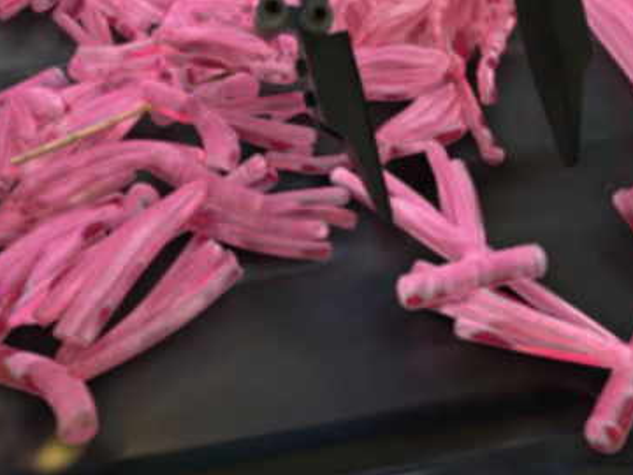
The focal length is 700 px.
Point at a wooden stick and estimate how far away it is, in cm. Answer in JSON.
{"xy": [78, 136], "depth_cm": 30.0}
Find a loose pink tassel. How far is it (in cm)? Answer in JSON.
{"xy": [104, 271], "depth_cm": 25.4}
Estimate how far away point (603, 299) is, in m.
0.281
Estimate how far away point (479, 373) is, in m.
0.262
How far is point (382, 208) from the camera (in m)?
0.219
